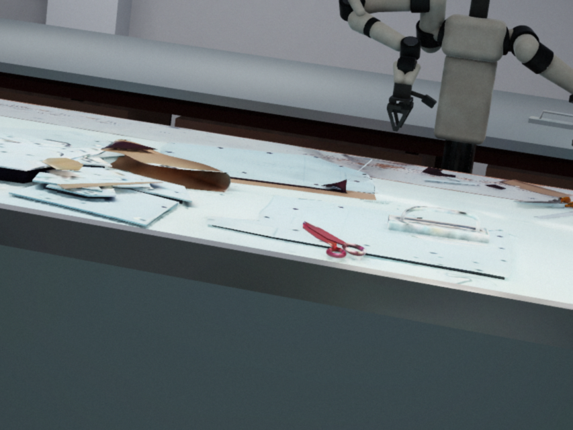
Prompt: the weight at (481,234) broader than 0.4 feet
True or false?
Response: False.

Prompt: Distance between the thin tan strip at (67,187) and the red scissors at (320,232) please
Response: ~2 feet.

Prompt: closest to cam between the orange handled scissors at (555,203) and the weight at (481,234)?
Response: The weight.

